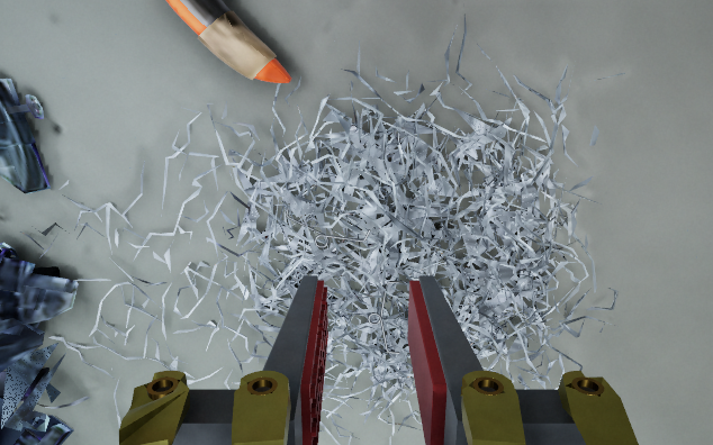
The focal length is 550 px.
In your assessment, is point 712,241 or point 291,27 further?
point 712,241

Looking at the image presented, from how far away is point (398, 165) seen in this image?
0.660 ft

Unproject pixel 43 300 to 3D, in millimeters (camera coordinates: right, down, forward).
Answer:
(-122, 30, 212)

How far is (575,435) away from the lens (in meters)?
0.105

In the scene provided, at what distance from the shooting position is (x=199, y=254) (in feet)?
0.711

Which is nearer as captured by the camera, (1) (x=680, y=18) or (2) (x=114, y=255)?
(1) (x=680, y=18)

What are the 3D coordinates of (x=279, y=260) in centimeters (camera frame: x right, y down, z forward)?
(-3.1, 1.5, 21.7)

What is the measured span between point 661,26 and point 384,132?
102 millimetres

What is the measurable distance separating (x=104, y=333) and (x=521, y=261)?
0.565ft

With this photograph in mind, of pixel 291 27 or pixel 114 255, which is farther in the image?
pixel 114 255

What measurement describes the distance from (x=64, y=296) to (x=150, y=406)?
136 millimetres

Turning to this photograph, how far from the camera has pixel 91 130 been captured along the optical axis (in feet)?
0.662

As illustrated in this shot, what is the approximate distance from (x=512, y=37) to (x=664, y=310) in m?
0.127

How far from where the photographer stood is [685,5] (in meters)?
0.187

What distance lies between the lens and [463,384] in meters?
0.110

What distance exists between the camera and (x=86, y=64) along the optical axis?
19.5 cm

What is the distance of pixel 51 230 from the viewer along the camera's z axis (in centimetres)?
21.4

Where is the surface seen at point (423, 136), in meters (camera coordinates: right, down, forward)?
(0.025, -0.032, 0.202)

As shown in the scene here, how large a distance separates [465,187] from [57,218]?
15.8cm

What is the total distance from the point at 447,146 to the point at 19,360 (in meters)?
0.198

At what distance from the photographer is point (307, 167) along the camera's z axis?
20.3cm
